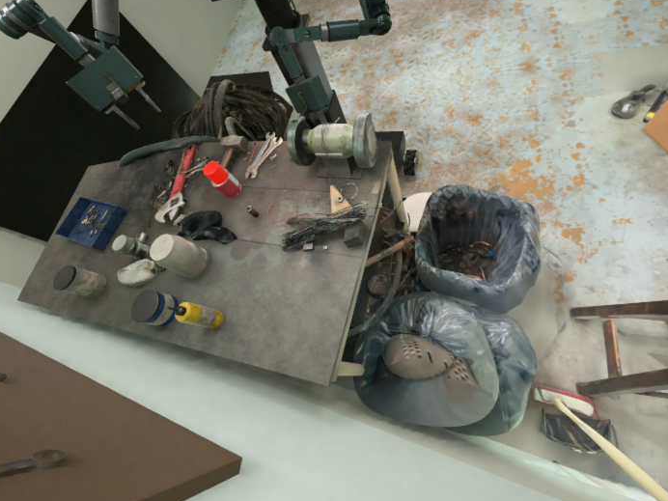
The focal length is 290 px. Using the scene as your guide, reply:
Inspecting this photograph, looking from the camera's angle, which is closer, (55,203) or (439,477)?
(439,477)

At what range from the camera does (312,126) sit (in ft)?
4.502

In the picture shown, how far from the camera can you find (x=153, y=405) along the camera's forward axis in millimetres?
582

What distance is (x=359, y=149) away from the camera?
0.779 m

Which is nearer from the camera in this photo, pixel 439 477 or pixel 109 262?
pixel 439 477

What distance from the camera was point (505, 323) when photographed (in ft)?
3.566

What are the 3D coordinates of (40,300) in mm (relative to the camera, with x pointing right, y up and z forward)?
(-1132, -193, 1188)

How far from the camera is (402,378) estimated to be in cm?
98.3

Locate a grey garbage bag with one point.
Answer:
(479, 359)

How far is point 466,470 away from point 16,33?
4.955 ft

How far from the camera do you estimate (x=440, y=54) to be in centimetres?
229.4

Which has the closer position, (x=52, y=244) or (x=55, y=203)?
(x=52, y=244)

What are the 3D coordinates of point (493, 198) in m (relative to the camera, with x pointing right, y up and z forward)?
(0.659, 0.215, 1.181)

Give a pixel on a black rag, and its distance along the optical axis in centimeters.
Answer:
(191, 224), 103.9 centimeters

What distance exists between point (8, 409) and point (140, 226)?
90.4cm

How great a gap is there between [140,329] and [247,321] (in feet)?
1.291

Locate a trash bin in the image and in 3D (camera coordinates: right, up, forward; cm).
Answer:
(474, 234), at (68.9, 8.1, 140.8)

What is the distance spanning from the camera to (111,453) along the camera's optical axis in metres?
0.351

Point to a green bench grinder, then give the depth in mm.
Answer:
(344,140), 817 mm

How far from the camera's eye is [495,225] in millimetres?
1274

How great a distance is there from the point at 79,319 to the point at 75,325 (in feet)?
0.714
